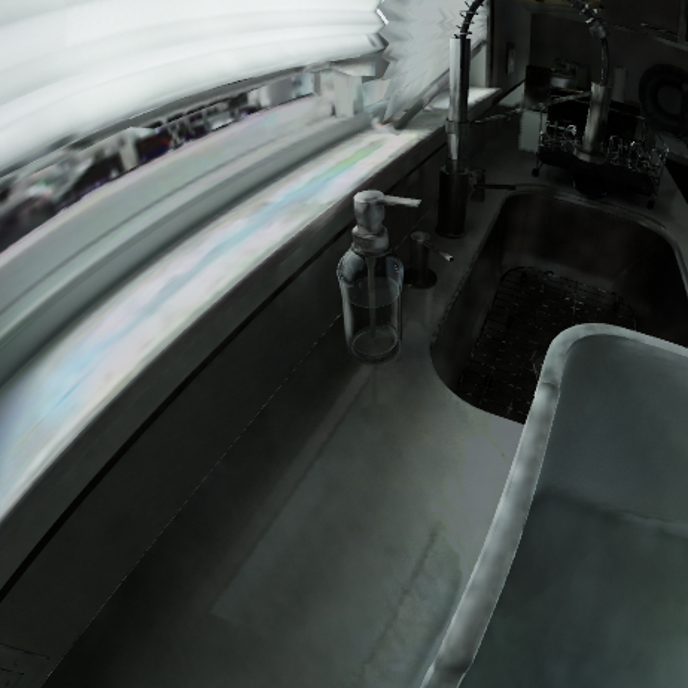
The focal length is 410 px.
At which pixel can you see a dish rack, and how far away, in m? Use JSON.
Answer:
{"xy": [548, 154], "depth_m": 0.855}

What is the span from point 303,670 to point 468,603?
216mm

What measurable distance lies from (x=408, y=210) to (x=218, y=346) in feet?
1.417

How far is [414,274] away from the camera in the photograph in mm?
564

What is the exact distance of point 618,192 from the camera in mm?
816

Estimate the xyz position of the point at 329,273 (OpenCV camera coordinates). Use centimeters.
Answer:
(-1.7, -8.3, 47.5)

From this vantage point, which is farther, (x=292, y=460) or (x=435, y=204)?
(x=435, y=204)

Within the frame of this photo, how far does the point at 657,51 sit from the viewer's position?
1288mm

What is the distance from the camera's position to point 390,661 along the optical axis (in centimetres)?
24.1

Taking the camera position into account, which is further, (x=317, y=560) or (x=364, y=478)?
(x=364, y=478)

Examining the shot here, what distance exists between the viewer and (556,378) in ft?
0.649

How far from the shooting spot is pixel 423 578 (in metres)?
0.290

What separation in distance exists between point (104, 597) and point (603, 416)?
0.445 metres

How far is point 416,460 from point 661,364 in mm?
234

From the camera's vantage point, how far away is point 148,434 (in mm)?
289

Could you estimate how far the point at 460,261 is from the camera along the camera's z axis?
0.608 m

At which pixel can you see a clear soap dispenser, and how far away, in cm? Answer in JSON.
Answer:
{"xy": [378, 328], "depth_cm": 42.3}

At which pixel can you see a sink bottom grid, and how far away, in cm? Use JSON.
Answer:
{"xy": [508, 323], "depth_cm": 82.1}

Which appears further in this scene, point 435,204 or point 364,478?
point 435,204

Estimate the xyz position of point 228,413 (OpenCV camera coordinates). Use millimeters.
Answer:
(-111, 67, 379)
